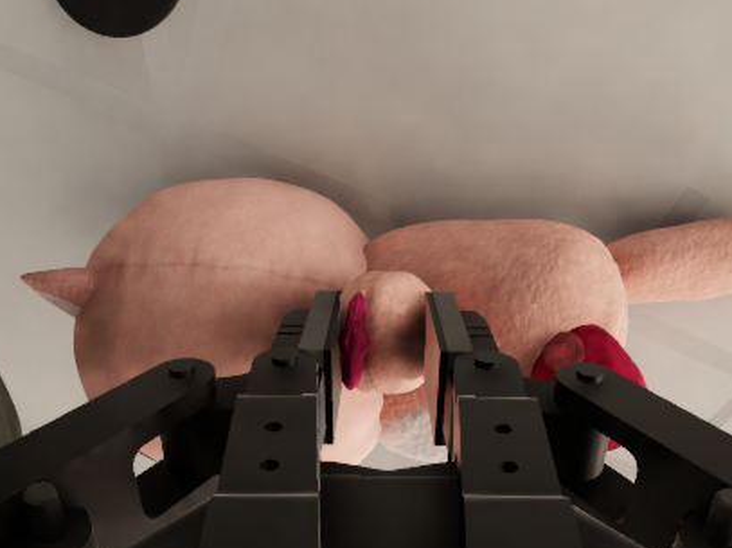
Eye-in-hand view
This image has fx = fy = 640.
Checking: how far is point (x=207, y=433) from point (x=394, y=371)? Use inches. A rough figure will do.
roughly 2 inches

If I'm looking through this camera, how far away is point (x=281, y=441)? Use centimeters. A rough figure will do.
roughly 8 centimeters

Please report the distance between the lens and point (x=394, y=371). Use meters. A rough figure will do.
roughly 0.14 meters

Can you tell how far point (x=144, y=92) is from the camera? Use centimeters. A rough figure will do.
roughly 22 centimeters

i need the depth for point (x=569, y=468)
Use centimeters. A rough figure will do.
roughly 11 centimeters

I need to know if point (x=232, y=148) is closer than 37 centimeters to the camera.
yes

